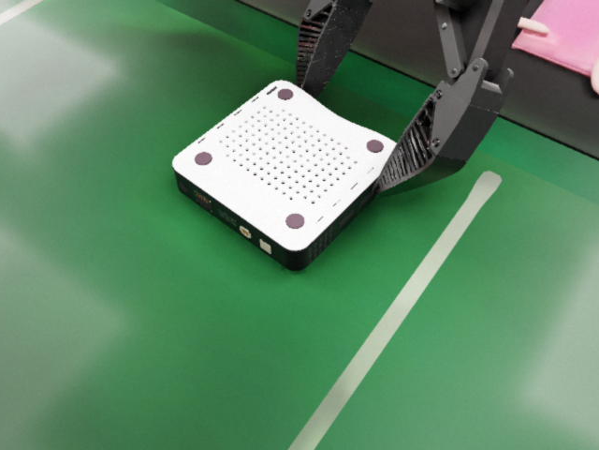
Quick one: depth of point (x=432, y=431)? 287 mm
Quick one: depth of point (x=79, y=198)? 373 mm
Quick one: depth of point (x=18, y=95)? 429 mm
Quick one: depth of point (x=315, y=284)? 336 mm
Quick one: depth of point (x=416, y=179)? 329 mm
